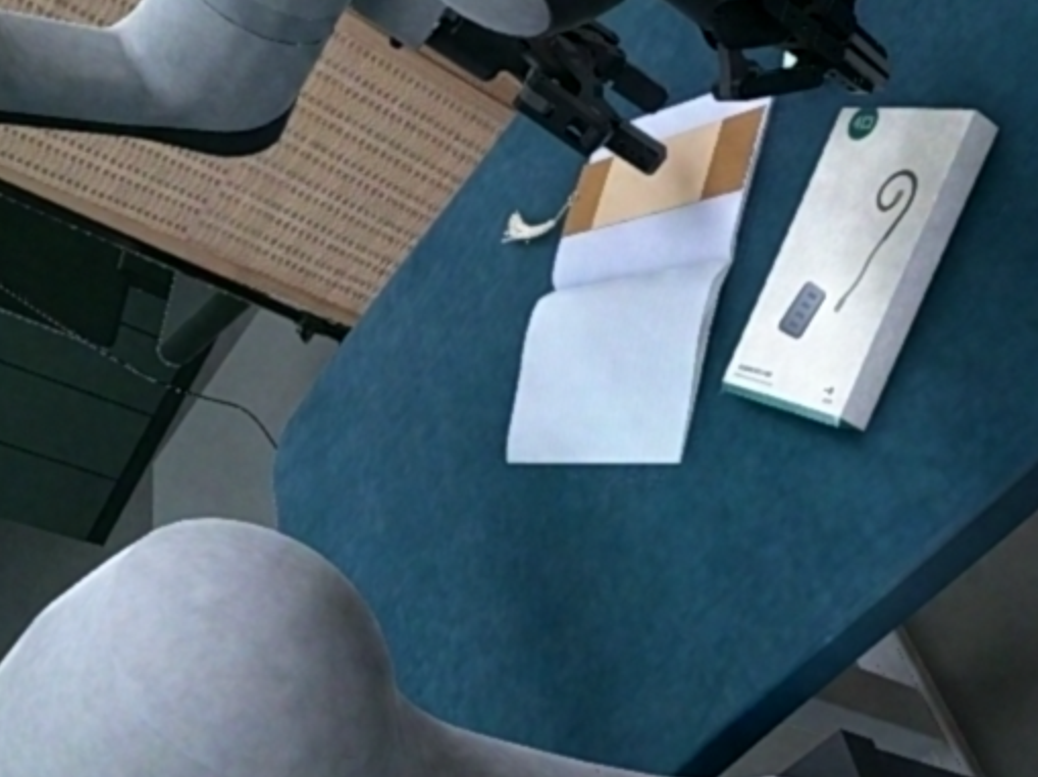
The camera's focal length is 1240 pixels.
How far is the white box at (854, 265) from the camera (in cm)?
71.9
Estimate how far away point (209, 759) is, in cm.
32.8
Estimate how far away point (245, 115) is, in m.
0.714
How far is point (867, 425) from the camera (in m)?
0.700
